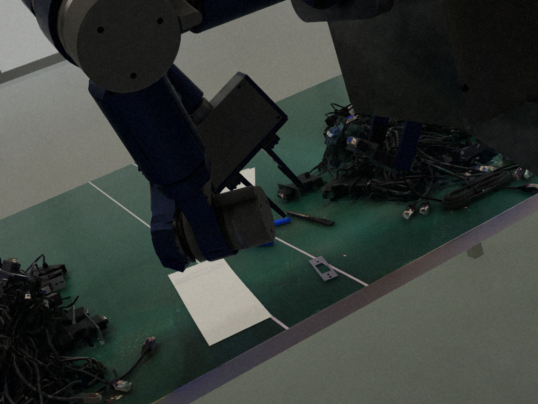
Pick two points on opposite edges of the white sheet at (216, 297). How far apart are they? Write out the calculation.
Physical size ≈ 9.6 cm
Opposite edges: (189, 313), (243, 282)
Size in pixels = √((243 − 189)² + (313 − 282)²) = 62 px
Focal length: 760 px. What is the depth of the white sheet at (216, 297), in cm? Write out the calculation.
Depth = focal length × physical size / size in pixels = 760 × 9.6 / 62 = 117.7 cm
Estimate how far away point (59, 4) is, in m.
0.524
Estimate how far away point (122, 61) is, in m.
0.514
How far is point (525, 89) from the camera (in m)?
0.625
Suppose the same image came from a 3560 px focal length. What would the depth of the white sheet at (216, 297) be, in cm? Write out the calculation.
Depth = focal length × physical size / size in pixels = 3560 × 9.6 / 62 = 551.2 cm
